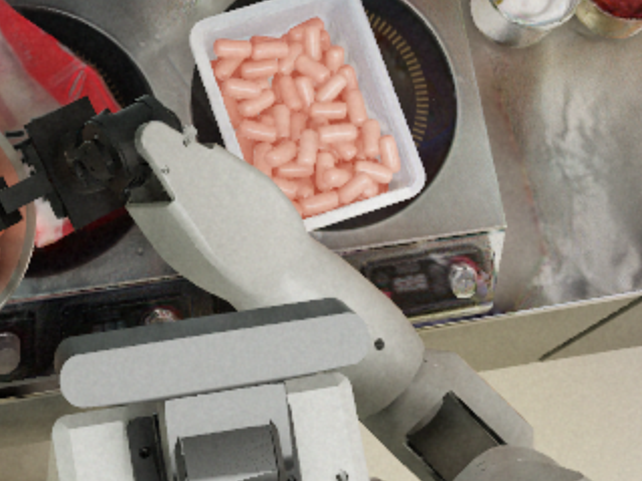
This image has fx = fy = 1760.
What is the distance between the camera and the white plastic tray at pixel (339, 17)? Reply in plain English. The estimated depth of the white plastic tray at pixel (339, 17) from the camera is 1.86 meters.
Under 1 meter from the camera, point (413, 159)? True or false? False.
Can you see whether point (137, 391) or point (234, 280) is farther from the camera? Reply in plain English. Comparing point (137, 391) with point (234, 280), the object at greater depth is point (234, 280).
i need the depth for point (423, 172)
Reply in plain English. Seen from the camera, point (423, 172) lies at a depth of 1.80 meters.
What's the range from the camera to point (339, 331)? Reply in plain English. From the viewpoint of this photo, point (339, 331) is 0.99 meters away.
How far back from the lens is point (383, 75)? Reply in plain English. From the lens, point (383, 75) is about 1.82 meters away.
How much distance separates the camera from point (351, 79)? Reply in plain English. From the viewpoint of this photo, point (351, 79) is 1.84 meters away.
